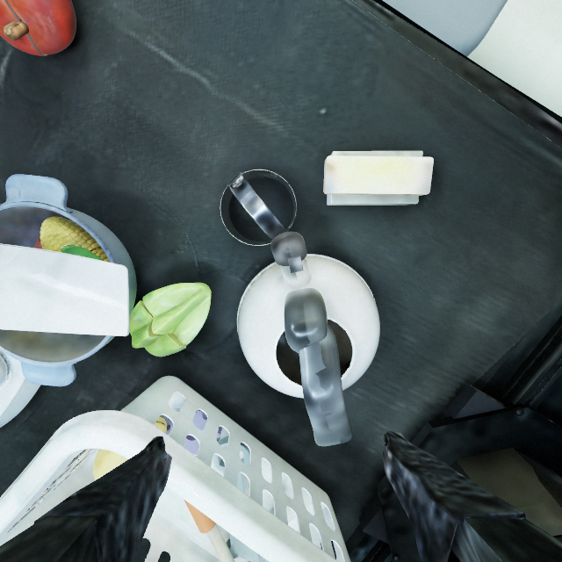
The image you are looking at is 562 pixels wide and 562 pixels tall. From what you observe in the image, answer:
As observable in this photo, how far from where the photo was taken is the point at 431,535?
6.1 centimetres

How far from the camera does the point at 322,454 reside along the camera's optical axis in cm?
29.6

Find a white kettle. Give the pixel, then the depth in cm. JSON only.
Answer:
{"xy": [318, 307], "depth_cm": 14.5}

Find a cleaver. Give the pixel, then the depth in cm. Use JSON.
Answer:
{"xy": [29, 290], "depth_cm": 17.2}

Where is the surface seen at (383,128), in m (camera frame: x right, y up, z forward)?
(0.083, 0.123, 0.232)

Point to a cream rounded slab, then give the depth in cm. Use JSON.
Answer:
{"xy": [374, 168], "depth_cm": 20.7}

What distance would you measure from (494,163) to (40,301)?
1.134 ft

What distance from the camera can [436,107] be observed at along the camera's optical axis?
0.229m

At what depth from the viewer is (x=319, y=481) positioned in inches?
11.95

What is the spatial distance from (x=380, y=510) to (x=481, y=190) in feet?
1.036

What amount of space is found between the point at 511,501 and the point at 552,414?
0.390 feet

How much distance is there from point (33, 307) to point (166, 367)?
128 millimetres

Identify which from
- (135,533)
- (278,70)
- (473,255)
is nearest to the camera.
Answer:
(135,533)

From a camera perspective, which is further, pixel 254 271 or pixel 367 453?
pixel 367 453

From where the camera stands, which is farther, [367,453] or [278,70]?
[367,453]

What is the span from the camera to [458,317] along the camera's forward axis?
0.265 meters

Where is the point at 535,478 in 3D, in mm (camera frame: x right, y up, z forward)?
(208, -161, 236)

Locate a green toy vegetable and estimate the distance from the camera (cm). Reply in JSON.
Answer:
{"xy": [144, 326], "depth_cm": 23.4}

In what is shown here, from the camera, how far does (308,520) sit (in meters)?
0.239

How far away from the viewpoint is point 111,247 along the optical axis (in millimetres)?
206

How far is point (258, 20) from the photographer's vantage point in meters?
0.217
